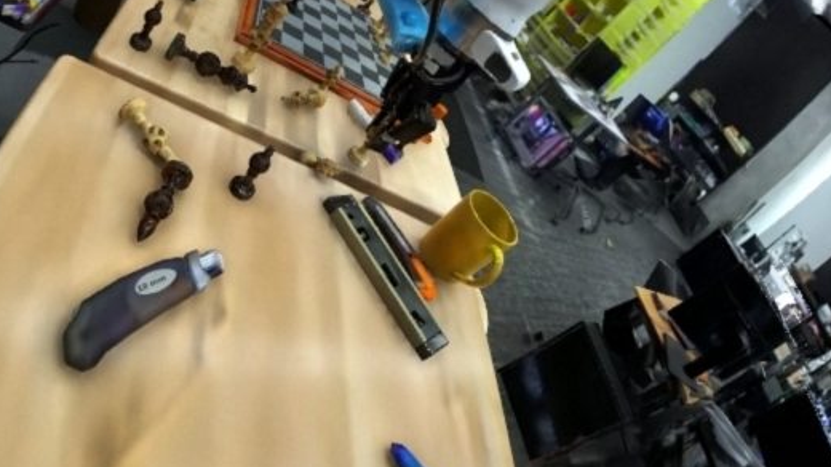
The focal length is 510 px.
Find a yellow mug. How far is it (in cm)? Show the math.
Pixel: (481, 216)
Edge pixels: (438, 278), (506, 209)
Apparent span = sqrt((506 - 438)**2 + (278 - 209)**2) = 97 px
True span ~ 12.8 cm
Depth = focal length * true span / apparent span = 510 * 12.8 / 97 = 67.3 cm
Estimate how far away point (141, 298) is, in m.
0.35
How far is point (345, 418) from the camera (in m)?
0.42
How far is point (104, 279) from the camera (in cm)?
36.6
